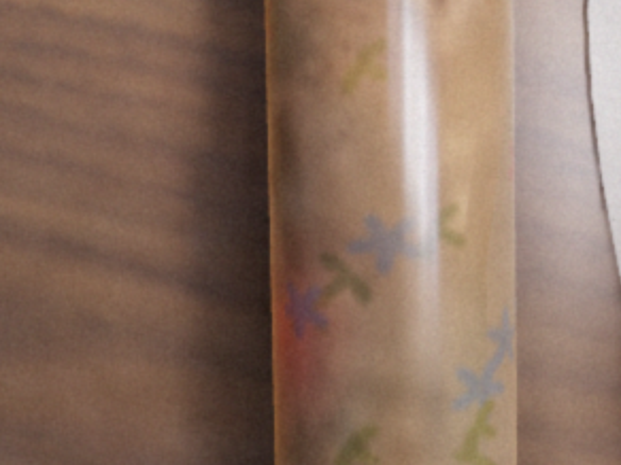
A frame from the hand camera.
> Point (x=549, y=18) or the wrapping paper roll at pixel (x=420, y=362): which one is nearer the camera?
Pretty sure it's the wrapping paper roll at pixel (x=420, y=362).
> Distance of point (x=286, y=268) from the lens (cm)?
That's 17.1 cm.
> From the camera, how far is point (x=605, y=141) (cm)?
I'd estimate 19.5 cm.
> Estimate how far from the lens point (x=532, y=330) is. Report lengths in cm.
About 19.8 cm from the camera.
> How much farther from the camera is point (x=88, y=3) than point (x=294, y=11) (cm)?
Point (x=88, y=3) is farther by 3.6 cm.
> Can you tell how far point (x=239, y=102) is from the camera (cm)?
The camera is 20.2 cm from point (x=239, y=102).
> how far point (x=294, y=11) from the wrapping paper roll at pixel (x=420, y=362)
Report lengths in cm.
My estimate is 5.3 cm.
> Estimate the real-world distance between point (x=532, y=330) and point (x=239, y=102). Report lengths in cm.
They're about 6.4 cm apart.
